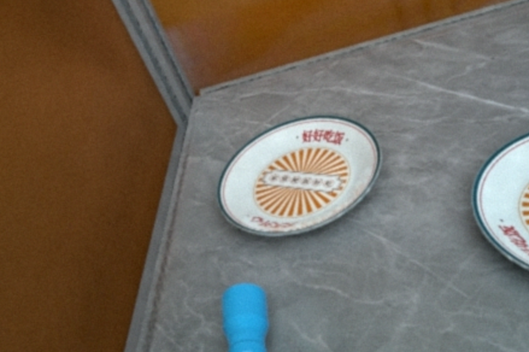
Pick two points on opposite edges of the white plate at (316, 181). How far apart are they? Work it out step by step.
Real size: about 17.7 cm
Edge pixels: (221, 213), (375, 136)
Size in pixels = sqrt((375 - 221)^2 + (213 - 136)^2) = 172 px
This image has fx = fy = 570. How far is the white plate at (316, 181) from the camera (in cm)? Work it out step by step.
Distance = focal length * real size / size in pixels = 570 * 17.7 / 172 = 58.7 cm
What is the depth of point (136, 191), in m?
0.679
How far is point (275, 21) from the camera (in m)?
0.806
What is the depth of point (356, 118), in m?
0.666
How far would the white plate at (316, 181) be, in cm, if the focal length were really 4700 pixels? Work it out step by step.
Distance = focal length * real size / size in pixels = 4700 * 17.7 / 172 = 483.7 cm
